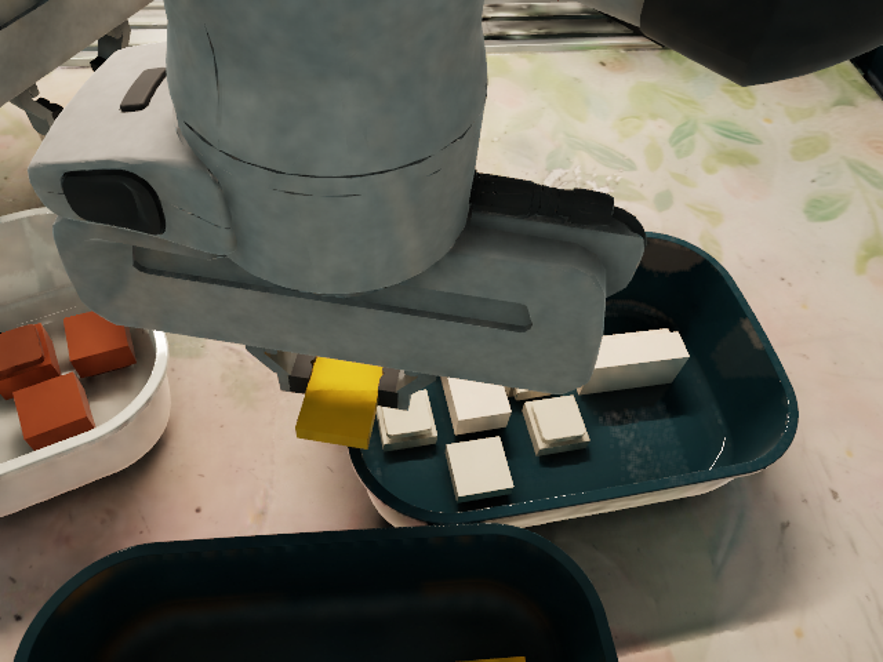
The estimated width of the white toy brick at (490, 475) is 33mm.
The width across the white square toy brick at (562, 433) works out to 32mm.
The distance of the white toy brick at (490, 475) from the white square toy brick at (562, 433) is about 51mm.
